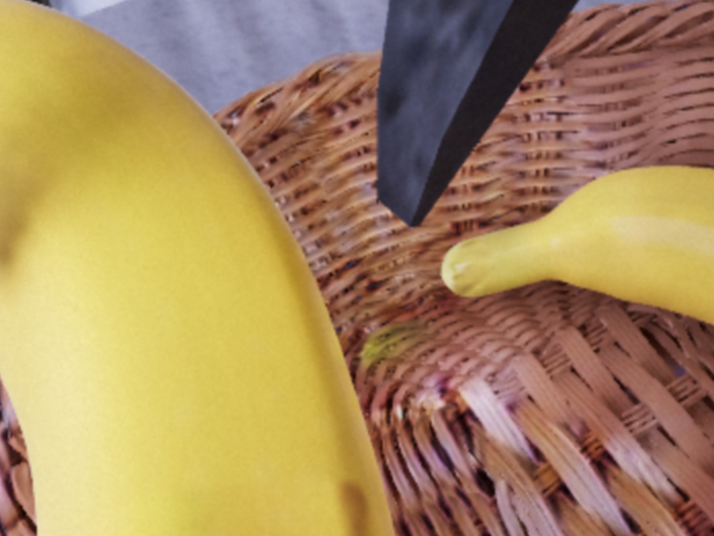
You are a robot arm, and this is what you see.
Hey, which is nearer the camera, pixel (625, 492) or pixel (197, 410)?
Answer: pixel (197, 410)
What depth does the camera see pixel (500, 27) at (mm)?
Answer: 123
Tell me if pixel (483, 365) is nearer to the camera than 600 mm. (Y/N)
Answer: Y
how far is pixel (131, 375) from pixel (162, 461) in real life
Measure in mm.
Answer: 11
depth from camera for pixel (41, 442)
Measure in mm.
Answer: 114
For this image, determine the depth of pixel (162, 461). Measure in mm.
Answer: 102
